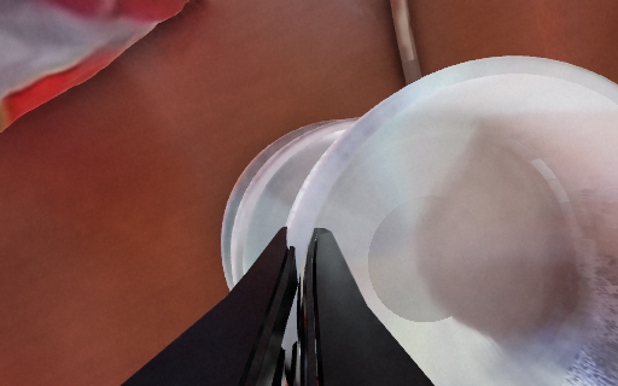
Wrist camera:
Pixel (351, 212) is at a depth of 13 cm.
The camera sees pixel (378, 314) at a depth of 13 cm.
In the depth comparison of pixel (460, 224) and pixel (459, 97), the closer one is pixel (459, 97).
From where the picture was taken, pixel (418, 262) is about 13 cm away.
